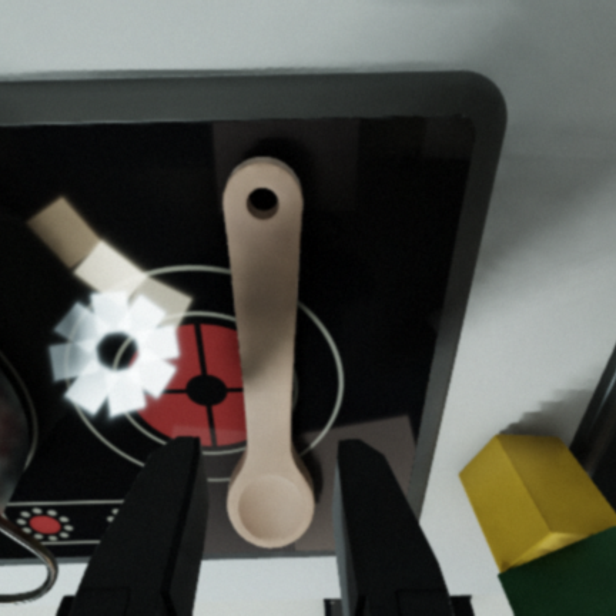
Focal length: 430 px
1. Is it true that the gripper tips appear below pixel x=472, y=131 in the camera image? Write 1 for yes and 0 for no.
1
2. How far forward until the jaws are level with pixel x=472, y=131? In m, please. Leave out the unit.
0.038
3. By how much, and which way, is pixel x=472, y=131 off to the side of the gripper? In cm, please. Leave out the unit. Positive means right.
+4.9
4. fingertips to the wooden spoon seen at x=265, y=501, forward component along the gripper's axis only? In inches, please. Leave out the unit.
0.9
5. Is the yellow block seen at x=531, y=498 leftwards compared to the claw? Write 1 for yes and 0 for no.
0
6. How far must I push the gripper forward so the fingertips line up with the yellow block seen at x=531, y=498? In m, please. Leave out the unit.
0.008
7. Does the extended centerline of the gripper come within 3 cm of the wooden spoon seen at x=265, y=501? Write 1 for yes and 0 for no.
0
